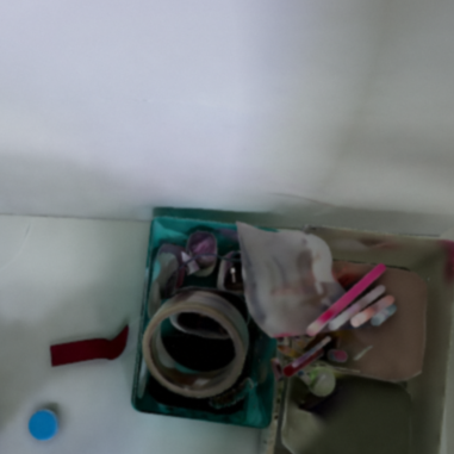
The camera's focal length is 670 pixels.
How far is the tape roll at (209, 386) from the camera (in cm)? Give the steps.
Actual size ≈ 10.0 cm
Edge pixels: (172, 391), (220, 296)
Size in pixels = √((220 - 172)² + (391 - 296)²) = 106 px
Depth = focal length × actual size / size in pixels = 670 × 10.0 / 106 = 63.2 cm
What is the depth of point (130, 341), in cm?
70.6
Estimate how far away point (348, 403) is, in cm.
61.6
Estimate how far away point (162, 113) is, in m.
0.476
